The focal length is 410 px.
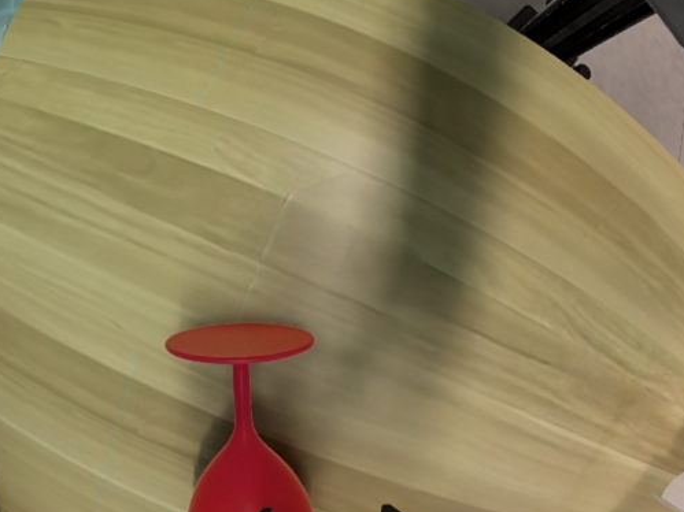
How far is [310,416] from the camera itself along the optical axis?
24.3 centimetres

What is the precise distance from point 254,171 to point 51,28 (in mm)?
192

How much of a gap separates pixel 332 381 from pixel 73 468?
21.0 centimetres

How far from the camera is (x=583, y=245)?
0.830ft

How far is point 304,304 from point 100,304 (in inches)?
5.12

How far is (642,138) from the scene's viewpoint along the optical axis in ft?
0.832

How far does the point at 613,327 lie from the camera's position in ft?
0.852

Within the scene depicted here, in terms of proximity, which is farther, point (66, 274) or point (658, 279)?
point (658, 279)

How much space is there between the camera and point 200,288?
0.761ft

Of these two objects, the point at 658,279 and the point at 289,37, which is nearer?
the point at 289,37

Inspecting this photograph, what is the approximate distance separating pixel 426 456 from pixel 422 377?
2.35 inches

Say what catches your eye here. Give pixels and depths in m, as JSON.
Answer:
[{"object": "red wine glass", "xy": [222, 490], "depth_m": 0.179}]

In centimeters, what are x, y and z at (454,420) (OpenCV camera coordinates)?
(7.7, 10.7, 25.2)

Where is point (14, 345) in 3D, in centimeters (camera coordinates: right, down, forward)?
(-23.1, 5.7, 22.1)

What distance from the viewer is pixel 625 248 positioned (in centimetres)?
25.7

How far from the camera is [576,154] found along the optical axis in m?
0.249

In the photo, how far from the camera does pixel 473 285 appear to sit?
247 millimetres
